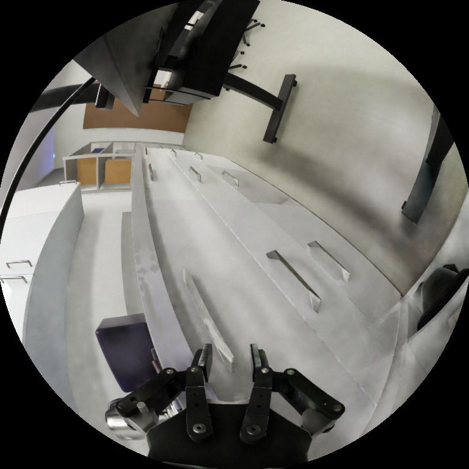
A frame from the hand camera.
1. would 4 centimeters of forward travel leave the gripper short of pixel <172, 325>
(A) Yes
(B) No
B
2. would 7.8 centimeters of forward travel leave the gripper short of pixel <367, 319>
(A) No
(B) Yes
B
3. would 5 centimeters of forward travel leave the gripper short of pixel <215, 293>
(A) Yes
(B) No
A
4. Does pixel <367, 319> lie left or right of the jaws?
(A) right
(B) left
A
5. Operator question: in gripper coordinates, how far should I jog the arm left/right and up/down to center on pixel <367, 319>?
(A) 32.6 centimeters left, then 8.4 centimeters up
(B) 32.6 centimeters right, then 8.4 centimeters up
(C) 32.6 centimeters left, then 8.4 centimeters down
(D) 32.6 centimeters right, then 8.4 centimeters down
D
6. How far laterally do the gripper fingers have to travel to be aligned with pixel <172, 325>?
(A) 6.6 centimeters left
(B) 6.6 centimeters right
A
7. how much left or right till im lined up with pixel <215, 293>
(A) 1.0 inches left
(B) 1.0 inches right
A
